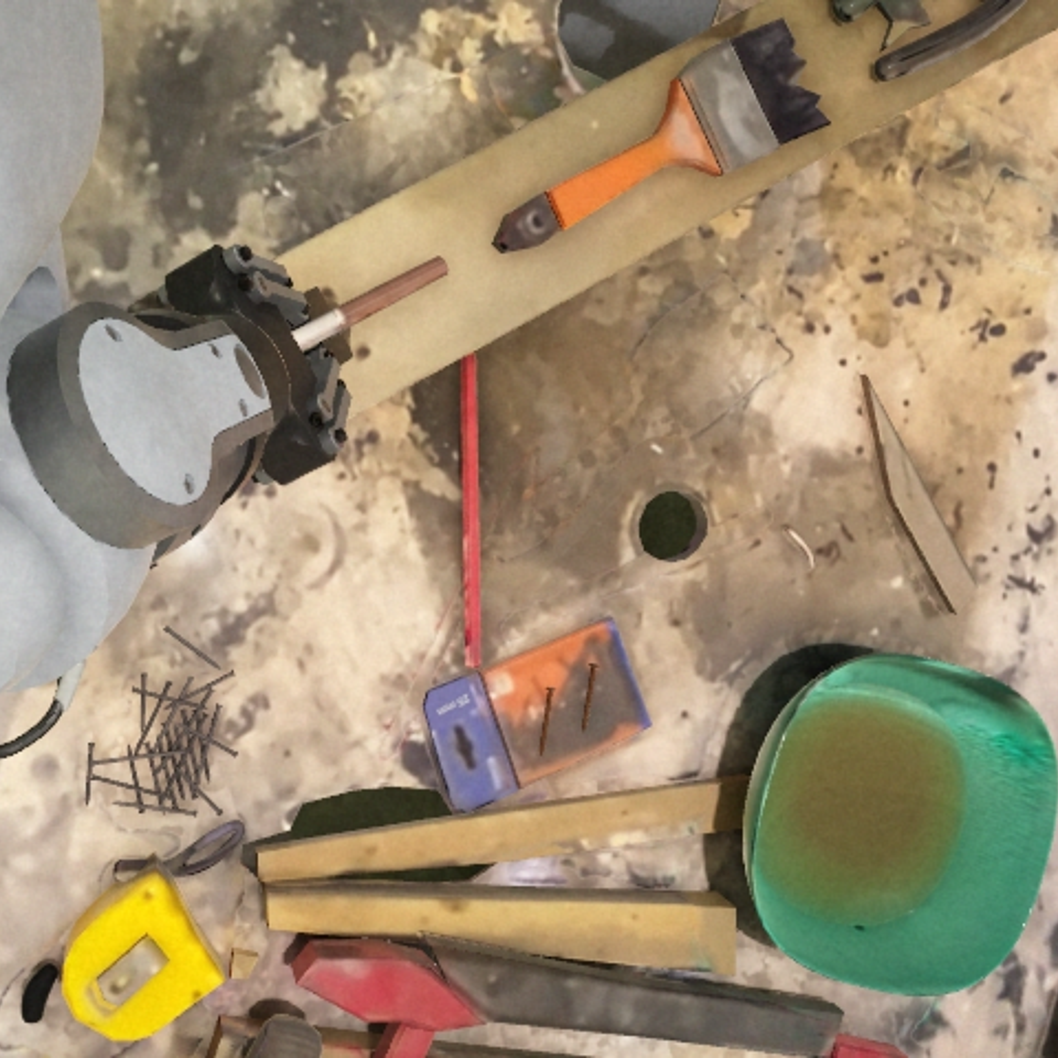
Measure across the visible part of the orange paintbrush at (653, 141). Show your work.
Real span: about 17.3 cm
Edge pixels: (502, 216), (801, 70)
Span in pixels = sqrt((801 - 502)^2 + (216 - 70)^2) = 333 px
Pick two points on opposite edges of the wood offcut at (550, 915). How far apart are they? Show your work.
Real span: about 25.2 cm
Edge pixels: (262, 887), (736, 934)
Span in pixels = sqrt((736 - 262)^2 + (934 - 887)^2) = 476 px
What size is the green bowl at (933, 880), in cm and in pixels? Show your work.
Real span: about 17.2 cm
Edge pixels: (857, 987), (938, 661)
Span in pixels = sqrt((938 - 857)^2 + (987 - 661)^2) = 336 px
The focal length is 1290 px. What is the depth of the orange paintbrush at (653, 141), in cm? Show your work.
Distance = focal length * real span / span in pixels = 1290 * 17.3 / 333 = 67.0 cm
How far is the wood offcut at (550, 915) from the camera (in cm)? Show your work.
Distance = focal length * real span / span in pixels = 1290 * 25.2 / 476 = 68.3 cm
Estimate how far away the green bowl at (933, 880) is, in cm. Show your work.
Distance = focal length * real span / span in pixels = 1290 * 17.2 / 336 = 66.0 cm
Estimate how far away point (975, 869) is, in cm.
69.9
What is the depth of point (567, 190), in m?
0.622
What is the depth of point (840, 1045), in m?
0.691
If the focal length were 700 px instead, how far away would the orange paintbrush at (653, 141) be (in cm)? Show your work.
Distance = focal length * real span / span in pixels = 700 * 17.3 / 333 = 36.4 cm
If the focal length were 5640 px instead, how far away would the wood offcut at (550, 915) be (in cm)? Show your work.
Distance = focal length * real span / span in pixels = 5640 * 25.2 / 476 = 298.6 cm
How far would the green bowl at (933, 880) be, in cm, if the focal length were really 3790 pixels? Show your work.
Distance = focal length * real span / span in pixels = 3790 * 17.2 / 336 = 194.0 cm
